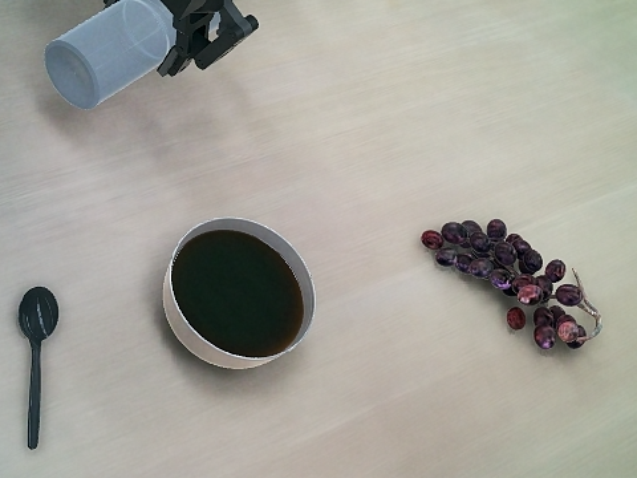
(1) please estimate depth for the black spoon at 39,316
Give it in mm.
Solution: About 1056 mm.
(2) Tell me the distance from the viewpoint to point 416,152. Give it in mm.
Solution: About 1285 mm.
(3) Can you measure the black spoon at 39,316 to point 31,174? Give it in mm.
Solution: About 120 mm.
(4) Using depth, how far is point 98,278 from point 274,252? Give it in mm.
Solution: About 134 mm.
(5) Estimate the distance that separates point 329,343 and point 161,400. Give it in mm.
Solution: About 154 mm.
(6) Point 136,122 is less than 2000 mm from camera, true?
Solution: Yes.
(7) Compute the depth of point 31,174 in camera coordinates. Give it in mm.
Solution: About 1111 mm.
